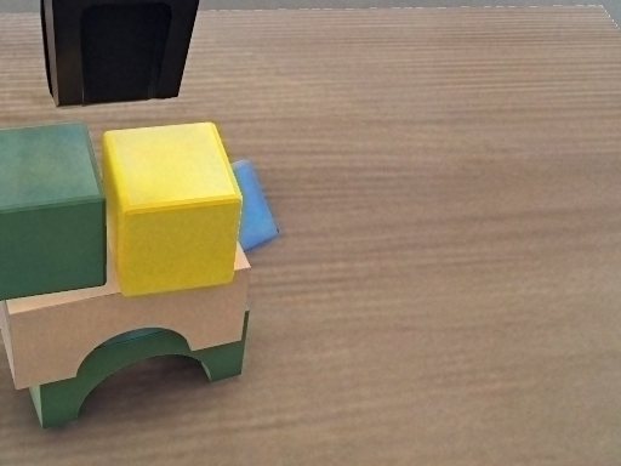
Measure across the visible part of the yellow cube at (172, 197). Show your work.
True span ≈ 4.1 cm
Edge pixels: (166, 126), (181, 289)
Apparent span = √((181 − 166)² + (289 − 126)²) = 164 px
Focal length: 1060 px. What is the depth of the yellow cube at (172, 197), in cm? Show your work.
Distance = focal length × true span ÷ apparent span = 1060 × 4.1 ÷ 164 = 26.5 cm
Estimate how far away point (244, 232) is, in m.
0.363
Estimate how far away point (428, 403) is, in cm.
32.7
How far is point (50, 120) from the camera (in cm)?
40.1
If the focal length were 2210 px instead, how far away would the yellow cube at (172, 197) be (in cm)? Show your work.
Distance = focal length × true span ÷ apparent span = 2210 × 4.1 ÷ 164 = 55.2 cm
